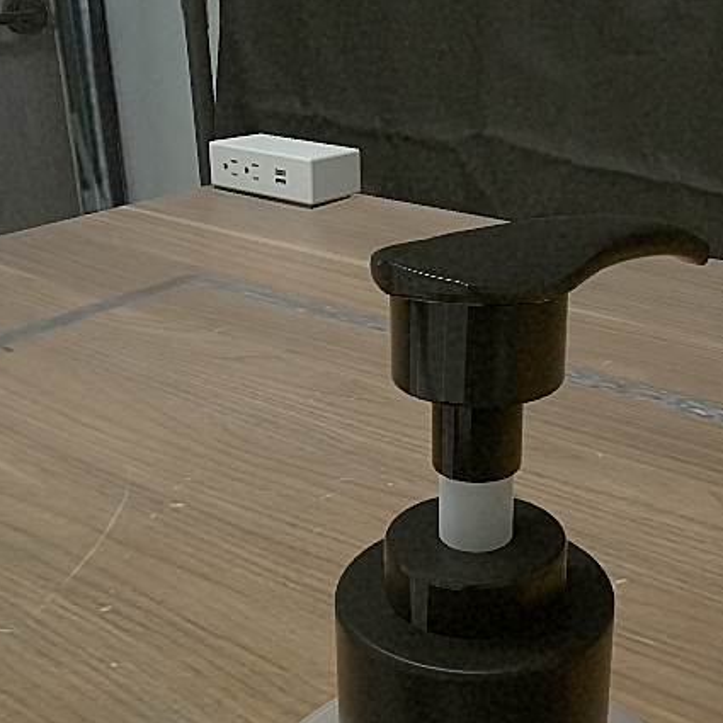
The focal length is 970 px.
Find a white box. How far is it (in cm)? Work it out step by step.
Location: (286, 169)
Edge pixels: (211, 159), (360, 183)
Apparent size = sqrt((360 - 211)**2 + (183 - 159)**2) = 151 px
True size ~ 15.5 cm
Depth = focal length * true size / apparent size = 970 * 15.5 / 151 = 99.6 cm
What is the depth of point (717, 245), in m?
0.804
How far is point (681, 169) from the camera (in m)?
0.804
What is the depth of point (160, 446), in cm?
49.2
